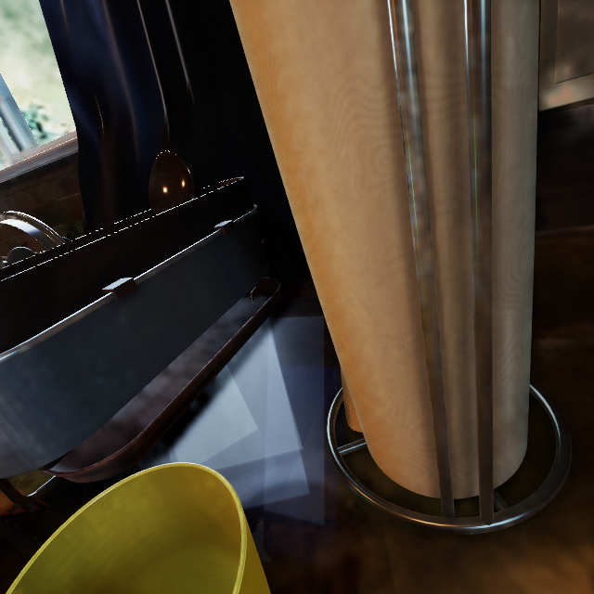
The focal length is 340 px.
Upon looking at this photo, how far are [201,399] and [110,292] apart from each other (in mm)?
128

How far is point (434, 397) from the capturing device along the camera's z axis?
0.13 metres

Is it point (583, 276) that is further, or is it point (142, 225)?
point (583, 276)

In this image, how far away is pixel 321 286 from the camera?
0.464 ft

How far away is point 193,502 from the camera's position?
13.7 cm

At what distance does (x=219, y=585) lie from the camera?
152 mm

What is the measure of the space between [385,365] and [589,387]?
0.16 meters

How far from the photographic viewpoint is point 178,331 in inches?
10.57

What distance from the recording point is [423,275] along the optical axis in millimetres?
108

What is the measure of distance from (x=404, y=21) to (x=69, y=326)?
0.21 meters

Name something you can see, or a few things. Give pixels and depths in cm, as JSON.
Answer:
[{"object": "dish rack", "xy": [208, 301], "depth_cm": 29.8}, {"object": "paper towel stand", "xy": [478, 70], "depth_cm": 7.9}]

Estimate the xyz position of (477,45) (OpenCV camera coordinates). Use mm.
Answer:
(41, -57, 77)

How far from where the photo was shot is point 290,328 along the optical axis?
1.222 feet

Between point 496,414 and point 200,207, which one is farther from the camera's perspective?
point 200,207

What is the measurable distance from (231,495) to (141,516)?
1.97 inches

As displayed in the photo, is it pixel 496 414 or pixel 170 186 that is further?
pixel 170 186

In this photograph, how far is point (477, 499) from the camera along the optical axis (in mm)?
170

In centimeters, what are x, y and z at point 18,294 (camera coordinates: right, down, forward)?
(-14.6, -0.1, 18.0)
